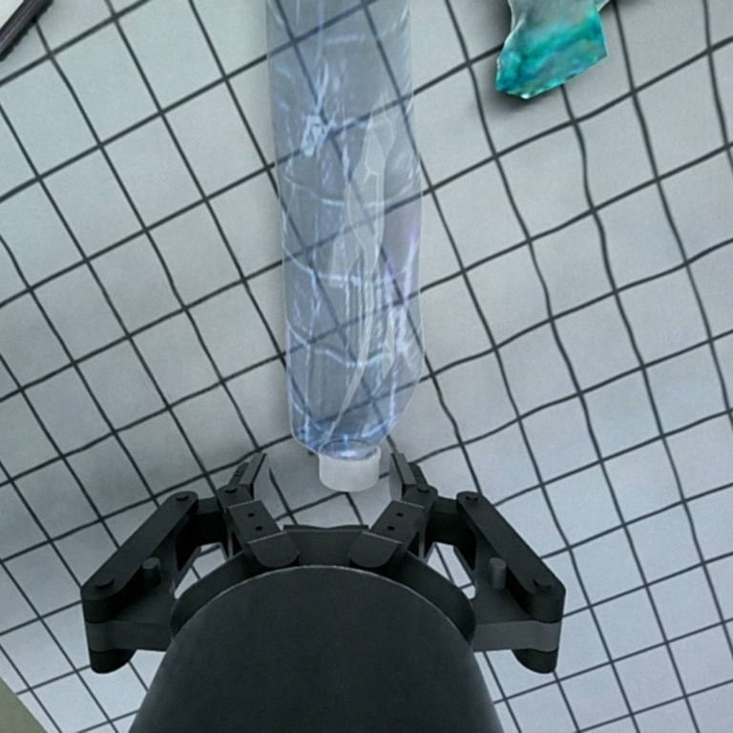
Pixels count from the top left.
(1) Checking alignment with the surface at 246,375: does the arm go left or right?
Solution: Left.
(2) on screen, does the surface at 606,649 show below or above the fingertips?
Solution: Below.
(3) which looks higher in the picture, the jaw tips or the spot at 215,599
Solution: The jaw tips.
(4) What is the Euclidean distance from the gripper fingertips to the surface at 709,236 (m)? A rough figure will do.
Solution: Approx. 0.24 m.
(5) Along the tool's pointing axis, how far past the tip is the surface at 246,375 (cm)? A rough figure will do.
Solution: Approx. 3 cm.
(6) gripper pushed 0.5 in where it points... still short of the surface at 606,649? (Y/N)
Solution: Y.
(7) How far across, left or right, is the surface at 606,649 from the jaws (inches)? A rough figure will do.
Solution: Right: 7 in.
